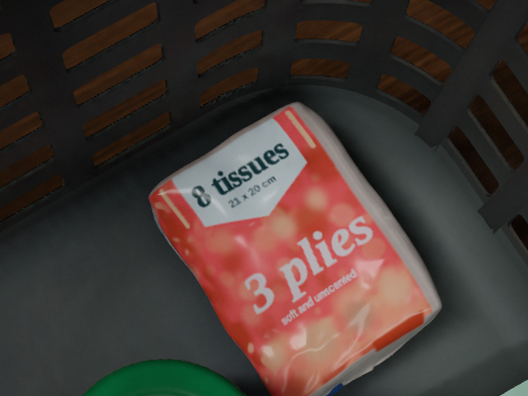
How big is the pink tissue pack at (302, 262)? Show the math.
Actual size ≈ 7.7 cm
Edges: (223, 141), (372, 368)
Size in the image = sqrt((372 - 223)^2 + (368 - 141)^2) = 272 px
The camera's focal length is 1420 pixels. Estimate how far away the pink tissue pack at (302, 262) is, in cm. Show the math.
Depth = focal length * actual size / size in the image = 1420 * 7.7 / 272 = 40.2 cm
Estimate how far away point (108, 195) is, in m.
0.42
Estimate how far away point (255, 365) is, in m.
0.40
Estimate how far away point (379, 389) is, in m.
0.42
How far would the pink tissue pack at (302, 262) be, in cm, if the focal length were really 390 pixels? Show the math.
Depth = focal length * actual size / size in the image = 390 * 7.7 / 272 = 11.0 cm
